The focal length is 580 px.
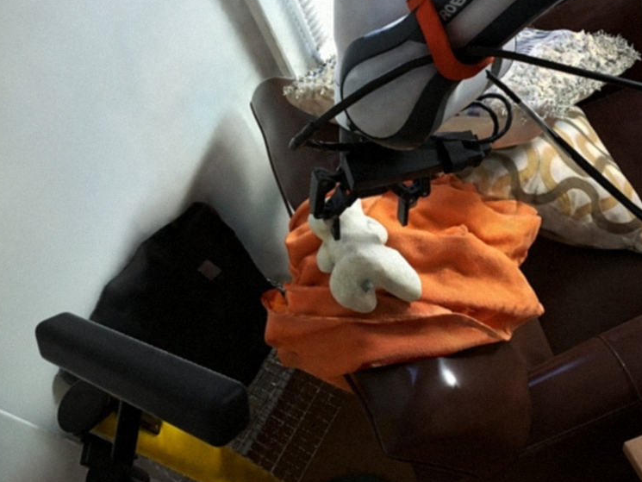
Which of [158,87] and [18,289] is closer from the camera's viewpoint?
[18,289]

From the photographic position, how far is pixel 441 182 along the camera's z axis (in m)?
0.934

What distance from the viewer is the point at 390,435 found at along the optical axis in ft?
2.413

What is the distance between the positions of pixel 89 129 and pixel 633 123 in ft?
3.703

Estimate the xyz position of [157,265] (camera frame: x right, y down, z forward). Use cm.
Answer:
(-33.7, 5.0, 119.4)

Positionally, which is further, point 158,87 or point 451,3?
point 158,87

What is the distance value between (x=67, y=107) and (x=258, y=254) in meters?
0.652

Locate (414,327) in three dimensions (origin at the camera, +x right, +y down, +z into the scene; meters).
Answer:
(0.125, 0.116, 0.778)

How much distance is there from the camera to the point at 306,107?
1.052 m

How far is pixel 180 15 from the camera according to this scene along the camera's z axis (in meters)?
1.154

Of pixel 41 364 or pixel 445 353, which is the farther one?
pixel 41 364

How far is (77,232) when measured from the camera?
3.564ft

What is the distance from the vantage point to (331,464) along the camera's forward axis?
1.598 metres

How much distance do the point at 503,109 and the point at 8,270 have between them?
85.7 cm

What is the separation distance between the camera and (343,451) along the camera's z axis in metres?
1.607

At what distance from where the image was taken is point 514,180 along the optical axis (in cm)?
100.1

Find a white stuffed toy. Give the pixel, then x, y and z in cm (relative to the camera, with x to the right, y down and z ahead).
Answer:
(360, 236), at (5.2, -0.6, 76.2)

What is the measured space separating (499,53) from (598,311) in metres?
0.853
